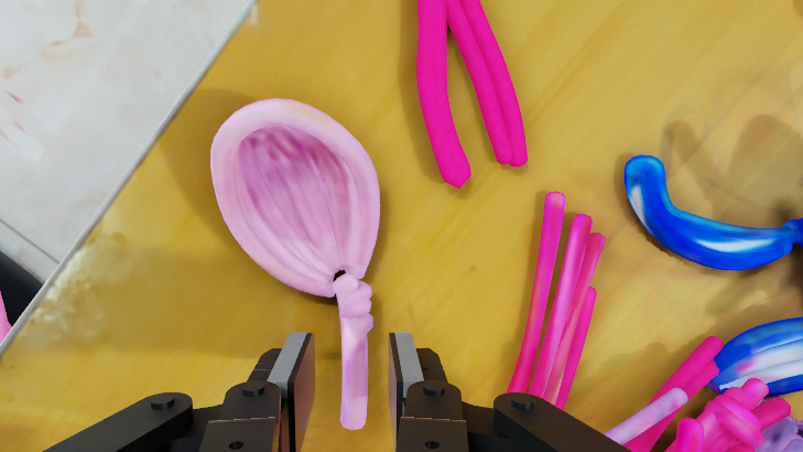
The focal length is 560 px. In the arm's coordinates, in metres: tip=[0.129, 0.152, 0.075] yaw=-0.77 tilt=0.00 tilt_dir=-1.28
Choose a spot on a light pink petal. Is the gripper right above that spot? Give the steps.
Light pink petal: at (292, 194)
Where the gripper would land: (351, 360)
Error right in the picture ≈ -0.018 m
Error up in the picture ≈ 0.049 m
Picture right, in the arm's axes = (cos(yaw), sin(yaw)) = (cos(-0.77), sin(-0.77)) = (0.718, -0.696)
Picture up, in the arm's axes = (-sin(yaw), cos(yaw)) = (0.696, 0.718)
Move = error right * picture right + error up * picture up = -0.018 * (0.718, -0.696) + 0.049 * (0.696, 0.718) = (0.021, 0.048) m
Target = tip + move = (0.129, 0.152) + (0.021, 0.048) = (0.150, 0.200) m
Distance to move = sqrt(0.021^2 + 0.048^2) = 0.052 m
Lined up (within 0.02 m)? 0.052 >= 0.02, so no
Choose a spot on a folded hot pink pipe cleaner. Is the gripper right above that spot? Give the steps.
Folded hot pink pipe cleaner: at (463, 15)
Where the gripper would land: (351, 360)
Error right in the picture ≈ 0.034 m
Error up in the picture ≈ 0.103 m
Picture right, in the arm's axes = (cos(yaw), sin(yaw)) = (cos(-0.77), sin(-0.77)) = (0.718, -0.696)
Picture up, in the arm's axes = (-sin(yaw), cos(yaw)) = (0.696, 0.718)
Move = error right * picture right + error up * picture up = 0.034 * (0.718, -0.696) + 0.103 * (0.696, 0.718) = (0.096, 0.050) m
Target = tip + move = (0.129, 0.152) + (0.096, 0.050) = (0.225, 0.202) m
Distance to move = sqrt(0.096^2 + 0.050^2) = 0.108 m
Lined up (within 0.02 m)? 0.108 >= 0.02, so no
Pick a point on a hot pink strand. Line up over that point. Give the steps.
Hot pink strand: at (570, 364)
Where the gripper would land: (351, 360)
Error right in the picture ≈ 0.073 m
Error up in the picture ≈ -0.008 m
Picture right, in the arm's axes = (cos(yaw), sin(yaw)) = (cos(-0.77), sin(-0.77)) = (0.718, -0.696)
Picture up, in the arm's axes = (-sin(yaw), cos(yaw)) = (0.696, 0.718)
Move = error right * picture right + error up * picture up = 0.073 * (0.718, -0.696) + (-0.008) * (0.696, 0.718) = (0.047, -0.057) m
Target = tip + move = (0.129, 0.152) + (0.047, -0.057) = (0.176, 0.095) m
Distance to move = sqrt(0.047^2 + (-0.057)^2) = 0.074 m
Lined up before moving (within 0.02 m)? 0.074 >= 0.02, so no
